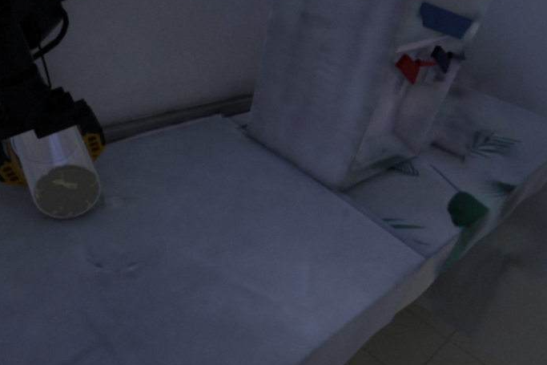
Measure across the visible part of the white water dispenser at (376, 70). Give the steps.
Actual size ~ 34.7 cm
Opposite edges: (263, 47), (450, 85)
Size in the image = sqrt((450 - 263)**2 + (85 - 47)**2) = 191 px
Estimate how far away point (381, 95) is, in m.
0.77
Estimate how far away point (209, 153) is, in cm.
78.4
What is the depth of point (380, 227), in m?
0.68
